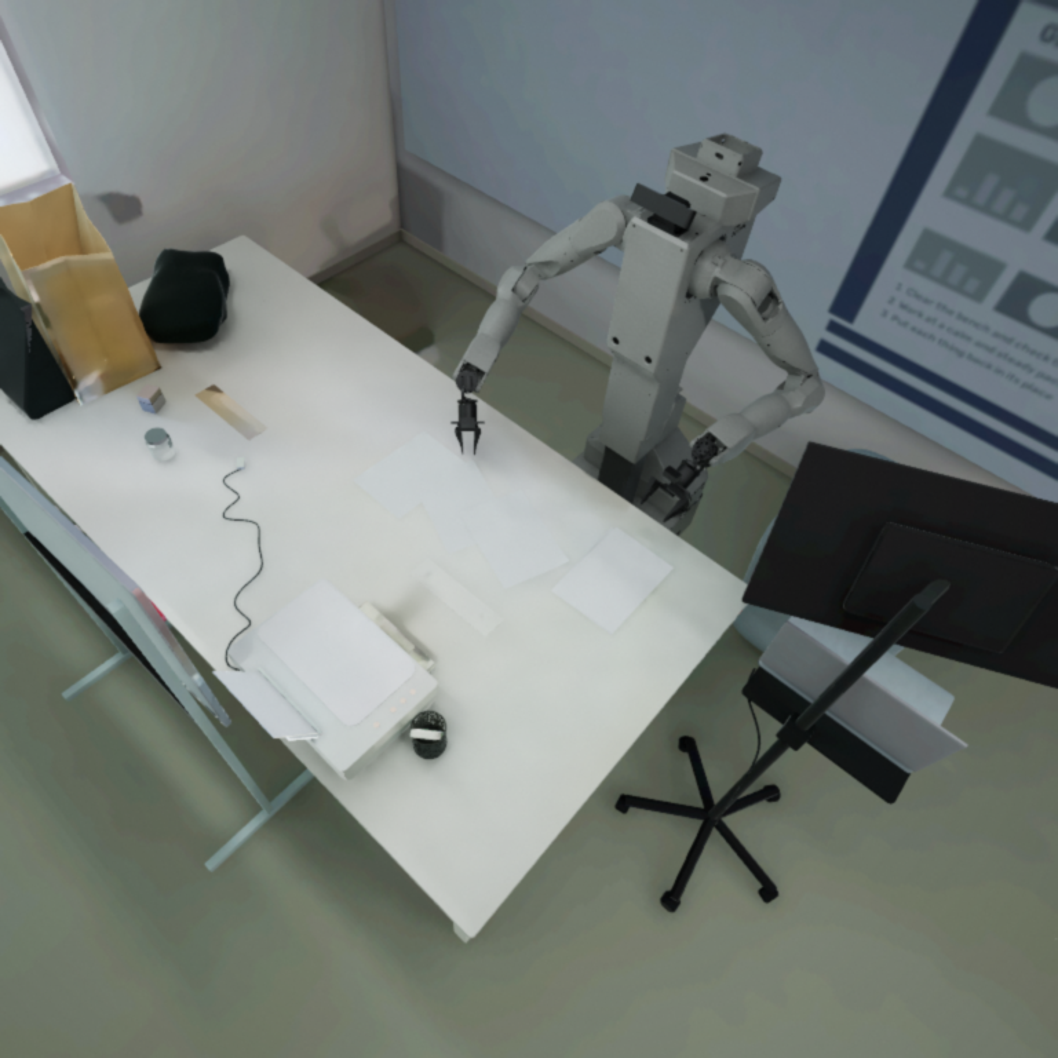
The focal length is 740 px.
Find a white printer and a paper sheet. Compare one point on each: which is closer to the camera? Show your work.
White printer: at (362, 701), depth: about 168.8 cm
Paper sheet: at (449, 495), depth: about 225.0 cm
Depths: 168.8 < 225.0
Closer to the camera: white printer
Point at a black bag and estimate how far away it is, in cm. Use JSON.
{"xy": [189, 288], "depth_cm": 254.2}
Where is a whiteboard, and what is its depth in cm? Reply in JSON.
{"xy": [138, 639], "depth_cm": 140.4}
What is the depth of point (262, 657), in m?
1.736
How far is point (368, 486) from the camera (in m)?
2.246
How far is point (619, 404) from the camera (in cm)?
245.5
